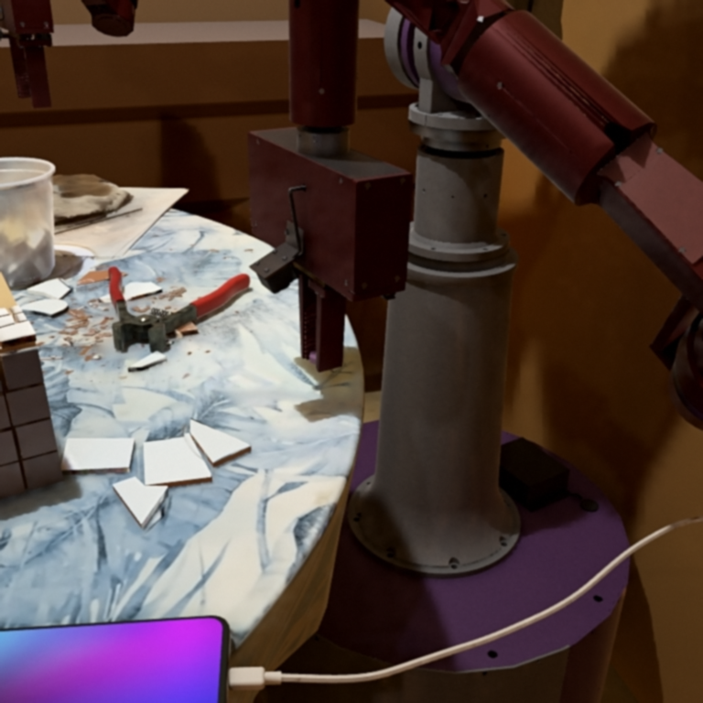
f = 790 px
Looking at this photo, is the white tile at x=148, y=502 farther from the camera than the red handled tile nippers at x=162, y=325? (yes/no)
no
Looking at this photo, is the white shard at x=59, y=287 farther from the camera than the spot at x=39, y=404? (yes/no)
yes
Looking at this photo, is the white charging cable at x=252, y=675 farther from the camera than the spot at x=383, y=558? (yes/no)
no
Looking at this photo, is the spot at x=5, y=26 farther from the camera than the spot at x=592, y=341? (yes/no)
no
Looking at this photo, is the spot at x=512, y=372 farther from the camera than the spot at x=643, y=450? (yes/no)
yes
